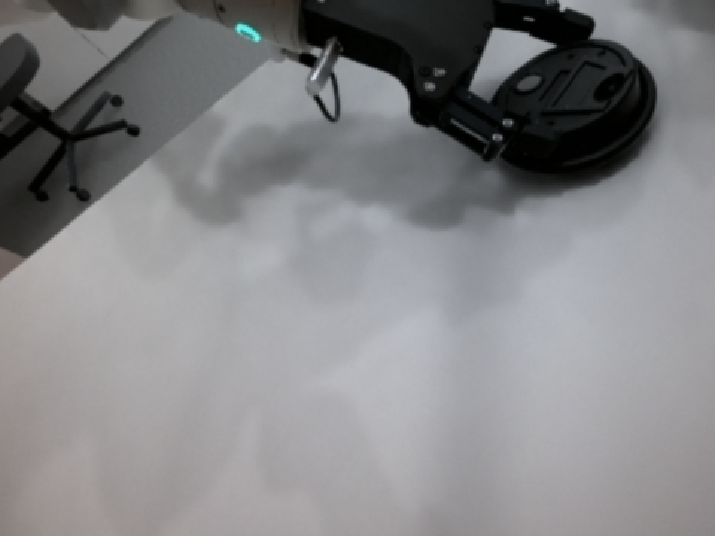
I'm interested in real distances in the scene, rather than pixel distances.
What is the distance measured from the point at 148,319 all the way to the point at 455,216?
250mm

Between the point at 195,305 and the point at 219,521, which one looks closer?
the point at 219,521

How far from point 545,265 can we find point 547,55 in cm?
12.5

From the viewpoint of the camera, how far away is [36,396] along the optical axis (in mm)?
382

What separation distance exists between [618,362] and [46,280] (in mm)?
494

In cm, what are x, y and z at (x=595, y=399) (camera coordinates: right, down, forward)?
(10.5, 5.8, 19.8)

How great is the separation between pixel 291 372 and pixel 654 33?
0.296m

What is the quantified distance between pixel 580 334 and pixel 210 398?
0.225 m

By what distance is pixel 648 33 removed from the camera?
0.265m

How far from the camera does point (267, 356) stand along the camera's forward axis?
0.955 ft

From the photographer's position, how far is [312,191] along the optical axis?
0.338 metres

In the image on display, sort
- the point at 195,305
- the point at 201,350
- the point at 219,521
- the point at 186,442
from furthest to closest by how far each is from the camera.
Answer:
the point at 195,305
the point at 201,350
the point at 186,442
the point at 219,521

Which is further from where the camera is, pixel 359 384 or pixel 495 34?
pixel 495 34

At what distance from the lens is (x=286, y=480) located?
249 millimetres

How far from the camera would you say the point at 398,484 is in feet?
0.726

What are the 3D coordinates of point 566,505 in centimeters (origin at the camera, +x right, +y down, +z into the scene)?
(8.7, 9.9, 18.7)

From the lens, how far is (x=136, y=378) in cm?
33.7

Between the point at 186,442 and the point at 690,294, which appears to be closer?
the point at 690,294

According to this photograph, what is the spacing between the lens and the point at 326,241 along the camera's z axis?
0.310m

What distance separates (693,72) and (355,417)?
0.863 feet

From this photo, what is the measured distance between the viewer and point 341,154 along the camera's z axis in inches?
13.42

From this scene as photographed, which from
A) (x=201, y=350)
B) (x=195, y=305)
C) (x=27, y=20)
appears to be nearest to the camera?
(x=201, y=350)

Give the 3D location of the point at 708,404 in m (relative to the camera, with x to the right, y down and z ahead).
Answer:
(0.142, 0.055, 0.180)
